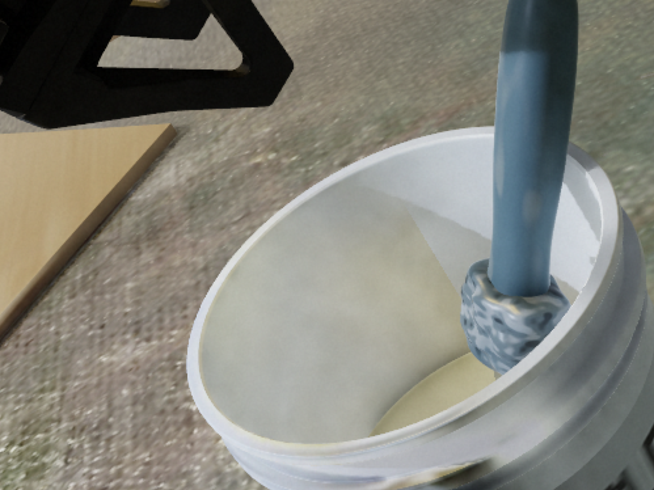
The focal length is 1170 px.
What's the camera depth reading for the plywood panel at pixel [30, 198] (millimeters)?
1041
Judging from the image, how far is the plywood panel at pixel [30, 198] from the point at [214, 53] (millimeters)?
230
What's the depth of the point at [274, 421] in this frame (millimeters)?
458
Which object lies further away from the lens, the point at [401, 199] or the point at [215, 275]?
point at [215, 275]
Please tell me the depth of the point at [244, 383] as seen from the camera. (in millimeters)
445
